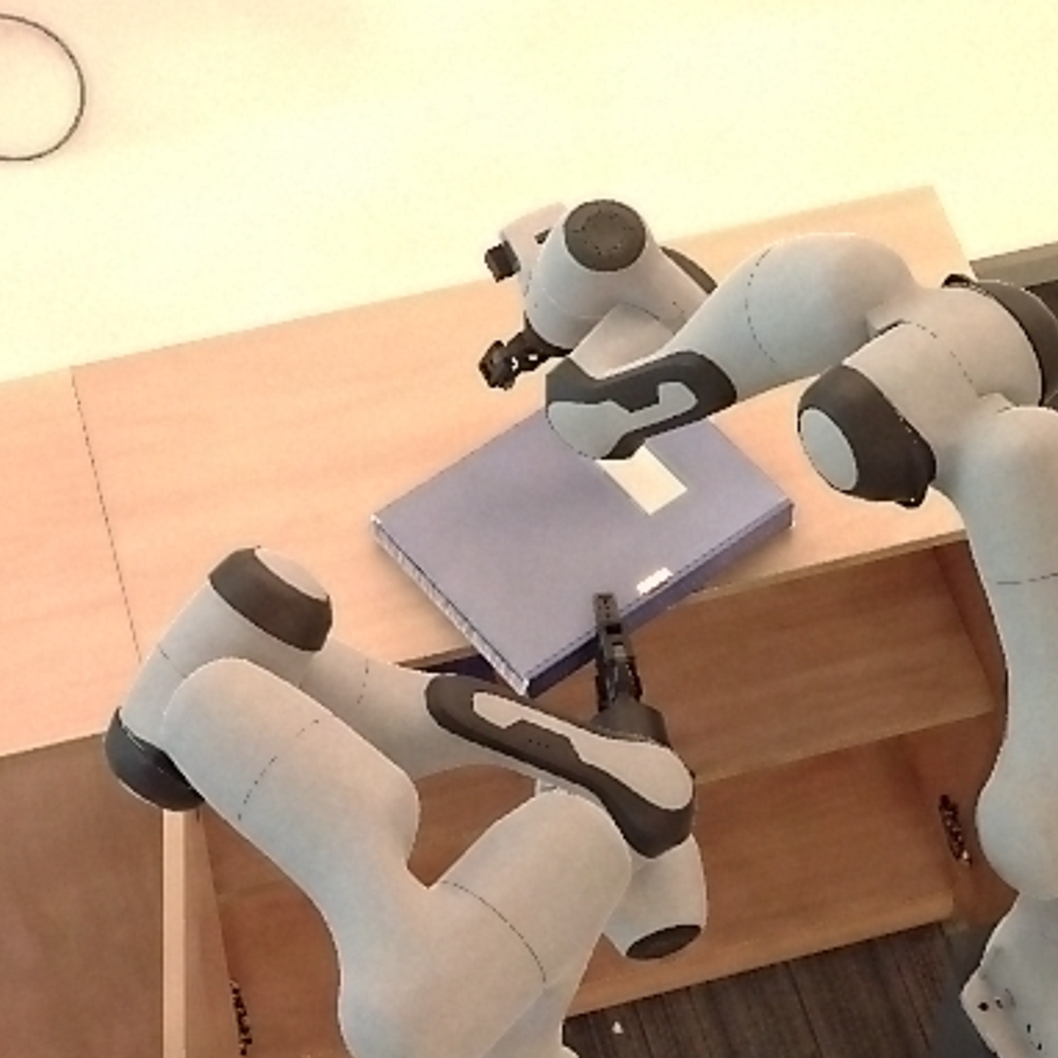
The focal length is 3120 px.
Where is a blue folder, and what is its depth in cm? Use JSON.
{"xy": [502, 555], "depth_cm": 288.0}
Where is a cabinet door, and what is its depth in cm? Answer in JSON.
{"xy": [206, 1051], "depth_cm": 289.3}
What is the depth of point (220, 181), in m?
3.392
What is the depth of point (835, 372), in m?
2.286
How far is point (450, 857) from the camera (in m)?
3.649
